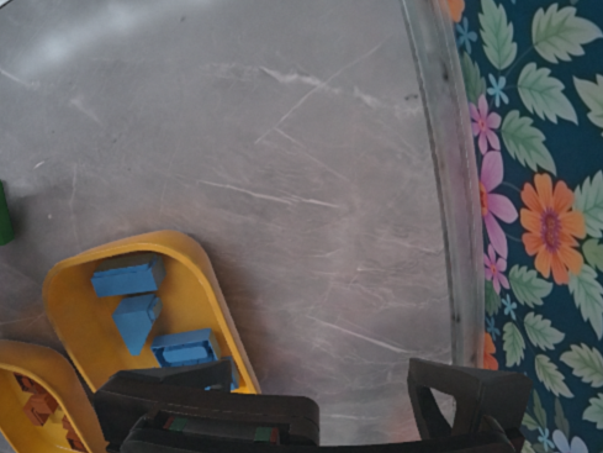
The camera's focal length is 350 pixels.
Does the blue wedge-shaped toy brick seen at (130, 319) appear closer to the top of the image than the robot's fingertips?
yes
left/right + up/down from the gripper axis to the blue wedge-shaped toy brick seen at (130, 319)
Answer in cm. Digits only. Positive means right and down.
[-17.2, 1.9]
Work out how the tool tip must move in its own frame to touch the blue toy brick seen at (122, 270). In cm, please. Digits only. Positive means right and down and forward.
[-17.0, -2.8, 10.2]
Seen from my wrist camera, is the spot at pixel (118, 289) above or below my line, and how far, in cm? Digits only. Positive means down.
-1.0
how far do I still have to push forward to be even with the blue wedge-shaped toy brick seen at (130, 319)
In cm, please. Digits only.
10.8
